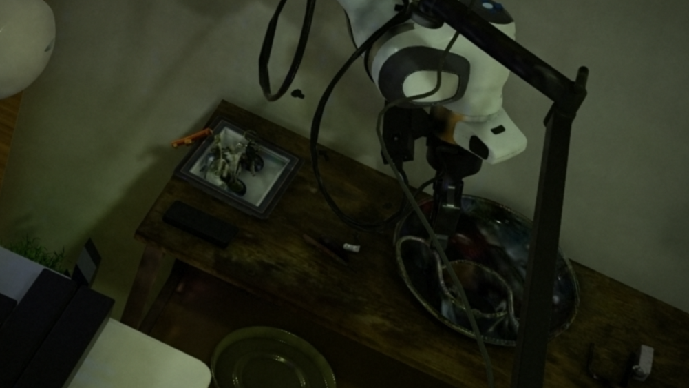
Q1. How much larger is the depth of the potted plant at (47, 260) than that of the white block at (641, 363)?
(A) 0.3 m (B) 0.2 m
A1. A

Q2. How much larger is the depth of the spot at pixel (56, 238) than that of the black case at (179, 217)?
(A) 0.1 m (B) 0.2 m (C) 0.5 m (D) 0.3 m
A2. C

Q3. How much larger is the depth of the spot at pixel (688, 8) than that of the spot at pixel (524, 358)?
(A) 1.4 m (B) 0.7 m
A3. B

